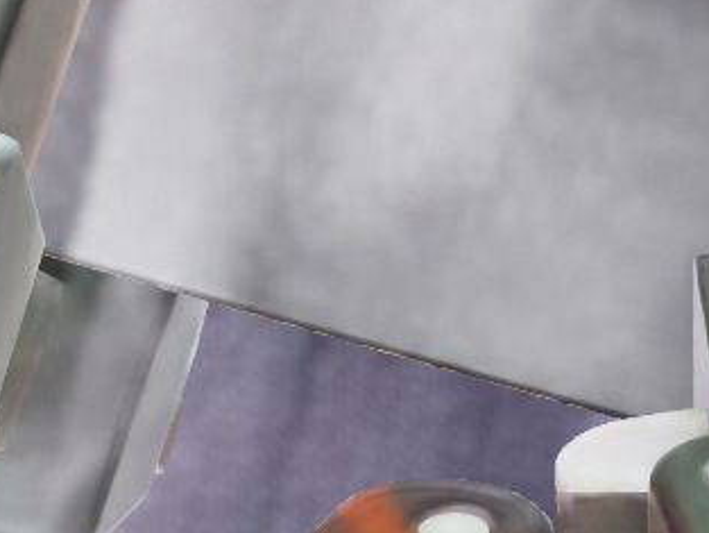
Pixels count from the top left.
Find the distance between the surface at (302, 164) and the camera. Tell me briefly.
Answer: It's roughly 192 mm from the lens.
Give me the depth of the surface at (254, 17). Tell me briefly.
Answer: Its depth is about 193 mm.
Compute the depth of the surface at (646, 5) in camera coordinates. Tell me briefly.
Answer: Estimated at 192 mm.
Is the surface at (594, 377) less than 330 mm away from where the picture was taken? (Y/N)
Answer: Y
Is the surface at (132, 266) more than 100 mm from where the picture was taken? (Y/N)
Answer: Y
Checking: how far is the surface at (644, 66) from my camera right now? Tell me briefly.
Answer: About 192 mm from the camera.
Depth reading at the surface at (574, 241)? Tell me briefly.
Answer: About 191 mm from the camera.
